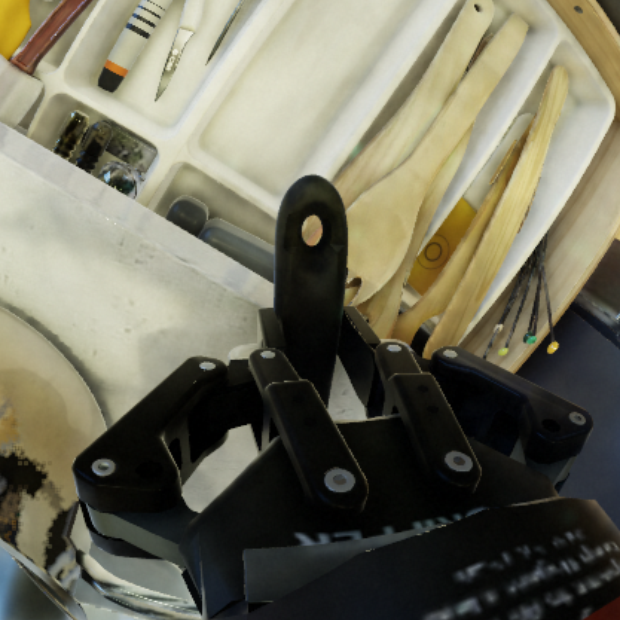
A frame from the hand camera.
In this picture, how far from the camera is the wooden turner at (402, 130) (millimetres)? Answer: Somewhere near 270 mm.
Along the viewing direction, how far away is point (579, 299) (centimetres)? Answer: Around 36.5 cm.
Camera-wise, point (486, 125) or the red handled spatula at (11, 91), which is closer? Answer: That would be the red handled spatula at (11, 91).
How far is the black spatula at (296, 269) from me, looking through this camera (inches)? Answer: 5.8 in, roughly.
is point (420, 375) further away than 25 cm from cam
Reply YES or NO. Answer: NO
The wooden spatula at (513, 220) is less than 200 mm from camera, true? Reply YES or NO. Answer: NO
